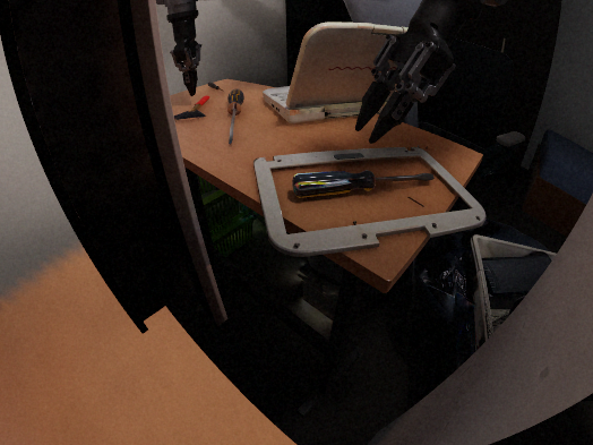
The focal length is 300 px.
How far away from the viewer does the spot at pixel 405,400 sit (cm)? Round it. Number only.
84
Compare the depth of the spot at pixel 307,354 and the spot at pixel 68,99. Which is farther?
spot at pixel 307,354
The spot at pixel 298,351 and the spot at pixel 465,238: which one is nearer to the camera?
spot at pixel 465,238
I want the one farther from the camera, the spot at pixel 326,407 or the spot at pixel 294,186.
spot at pixel 326,407
